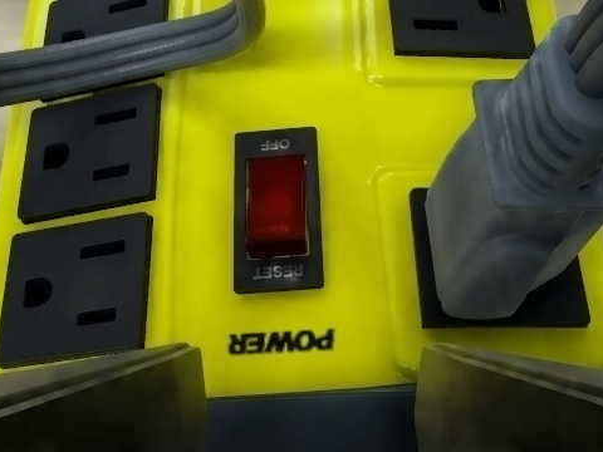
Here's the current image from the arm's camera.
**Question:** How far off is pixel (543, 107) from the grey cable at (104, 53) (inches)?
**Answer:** They're about 3.6 inches apart.

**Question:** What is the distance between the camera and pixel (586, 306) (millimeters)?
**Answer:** Maybe 134 millimeters.

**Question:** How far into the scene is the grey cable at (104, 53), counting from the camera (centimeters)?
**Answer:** Roughly 15.6 centimeters from the viewpoint.

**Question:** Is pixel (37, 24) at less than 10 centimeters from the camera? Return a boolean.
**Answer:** false

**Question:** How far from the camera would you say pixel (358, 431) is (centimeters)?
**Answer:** Looks like 12.3 centimeters.

